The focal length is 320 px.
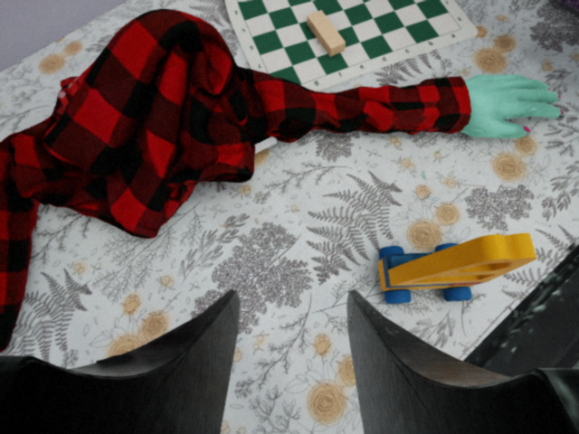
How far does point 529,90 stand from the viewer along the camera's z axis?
407mm

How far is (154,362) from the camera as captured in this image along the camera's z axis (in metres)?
0.070

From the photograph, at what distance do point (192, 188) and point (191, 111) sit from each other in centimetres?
10.3

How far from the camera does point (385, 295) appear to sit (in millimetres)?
348

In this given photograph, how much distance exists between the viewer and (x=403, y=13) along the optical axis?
50.2cm

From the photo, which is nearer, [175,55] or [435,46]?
[175,55]

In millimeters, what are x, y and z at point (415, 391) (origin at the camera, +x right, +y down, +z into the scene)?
(24, 34, 62)

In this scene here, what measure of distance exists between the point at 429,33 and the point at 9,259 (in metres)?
0.640

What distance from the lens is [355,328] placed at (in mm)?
122

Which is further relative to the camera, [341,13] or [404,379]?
[341,13]

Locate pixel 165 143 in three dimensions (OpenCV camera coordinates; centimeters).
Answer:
(-13.3, -7.9, 34.4)

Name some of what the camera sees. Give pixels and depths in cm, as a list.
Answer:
- small tan wooden block [327, 30]: 47.7 cm
- colourful toy block vehicle [462, 270]: 24.8 cm

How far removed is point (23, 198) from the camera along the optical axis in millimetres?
389

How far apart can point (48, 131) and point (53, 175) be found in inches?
2.61

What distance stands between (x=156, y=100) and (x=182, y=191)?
0.103 m

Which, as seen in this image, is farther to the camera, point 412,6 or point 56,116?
point 412,6

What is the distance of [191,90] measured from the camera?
33.4 cm

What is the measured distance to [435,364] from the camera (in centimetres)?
6.9
